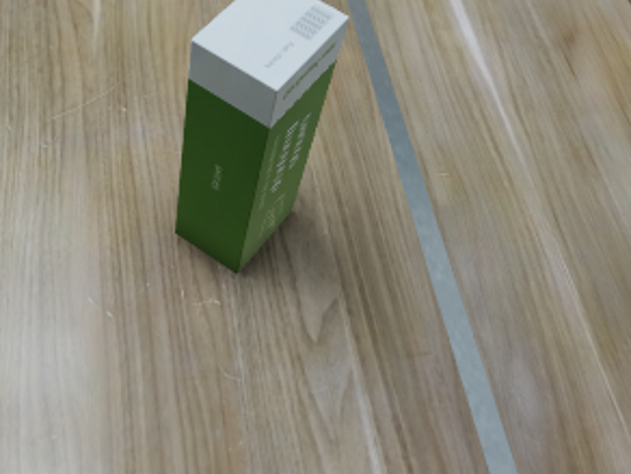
Along the camera's viewing axis, the spot at pixel (258,451) is 0.527 metres out.
Looking through the camera, the spot at pixel (141,310) is about 0.573 metres away.
Seen from the camera, the spot at pixel (14,351) lies at a depth of 0.543 metres.
Between the spot at pixel (526,150) and the spot at pixel (1,275), the greater distance from the camera belongs to the spot at pixel (526,150).
